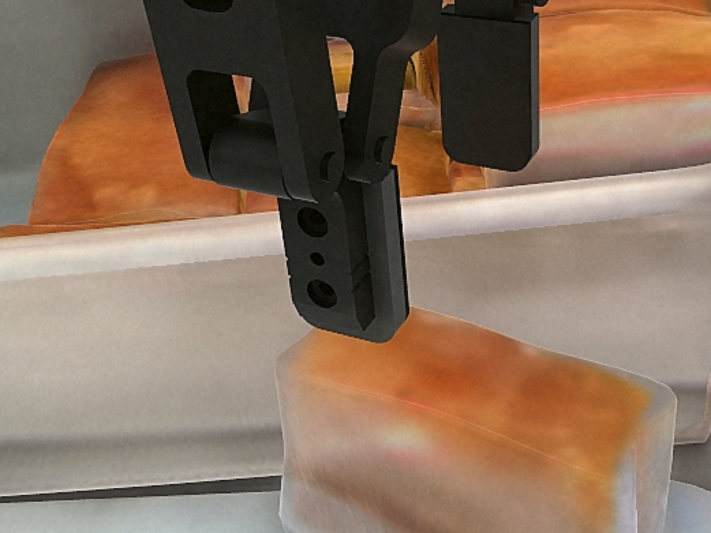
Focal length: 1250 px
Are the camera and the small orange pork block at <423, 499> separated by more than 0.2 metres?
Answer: Yes
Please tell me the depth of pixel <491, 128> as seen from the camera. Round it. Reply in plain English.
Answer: I'd say 0.29 metres.
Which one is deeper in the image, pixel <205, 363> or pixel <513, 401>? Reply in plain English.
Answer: Pixel <205, 363> is farther.
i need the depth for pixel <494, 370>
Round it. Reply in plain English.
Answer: 0.31 metres.
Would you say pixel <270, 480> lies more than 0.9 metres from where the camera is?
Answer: No
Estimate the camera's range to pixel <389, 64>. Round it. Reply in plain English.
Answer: I'd estimate 0.22 metres.
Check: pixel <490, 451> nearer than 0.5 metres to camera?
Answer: Yes
